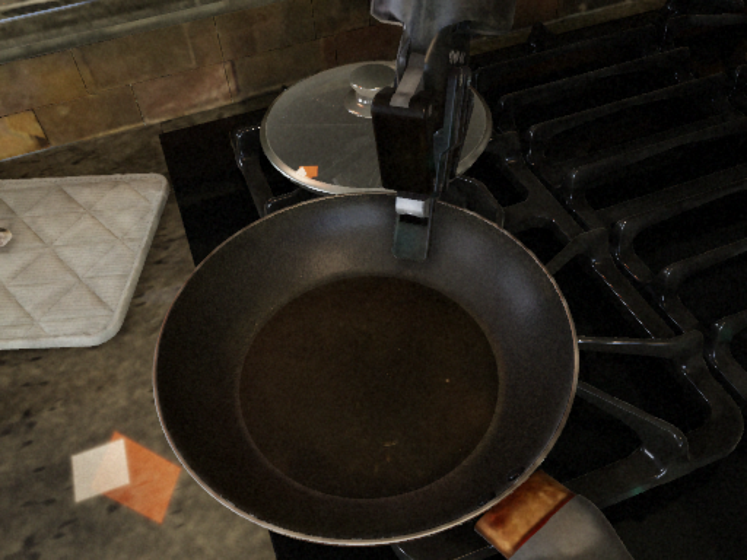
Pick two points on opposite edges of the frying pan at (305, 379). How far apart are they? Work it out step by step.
Real size ~ 20.2 cm
Edges: (154, 352), (576, 385)
Size in the image = sqrt((576 - 154)**2 + (385 - 352)**2) = 423 px
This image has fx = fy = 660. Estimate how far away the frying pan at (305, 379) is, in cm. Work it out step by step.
Distance = focal length * real size / size in the image = 660 * 20.2 / 423 = 31.5 cm
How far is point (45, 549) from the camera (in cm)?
39.6
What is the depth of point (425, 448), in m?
0.319
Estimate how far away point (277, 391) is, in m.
0.344
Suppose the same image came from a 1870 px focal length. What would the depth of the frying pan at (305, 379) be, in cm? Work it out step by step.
Distance = focal length * real size / size in the image = 1870 * 20.2 / 423 = 89.3 cm
